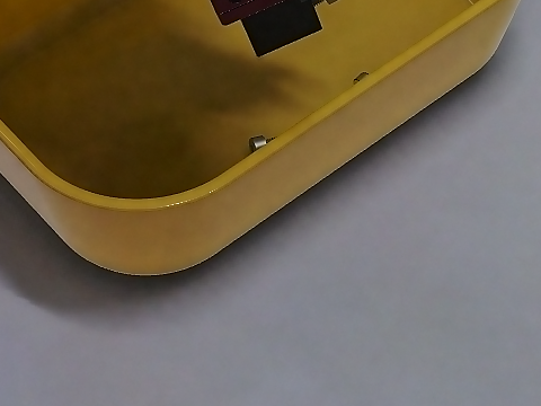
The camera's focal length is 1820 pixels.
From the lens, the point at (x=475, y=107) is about 76.6 cm away.
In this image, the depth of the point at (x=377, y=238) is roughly 72.6 cm.
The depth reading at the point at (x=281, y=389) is 68.5 cm.
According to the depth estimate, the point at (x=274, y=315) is 70.5 cm from the camera.
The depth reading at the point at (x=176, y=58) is 77.7 cm.
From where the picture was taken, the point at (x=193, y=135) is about 75.2 cm away.
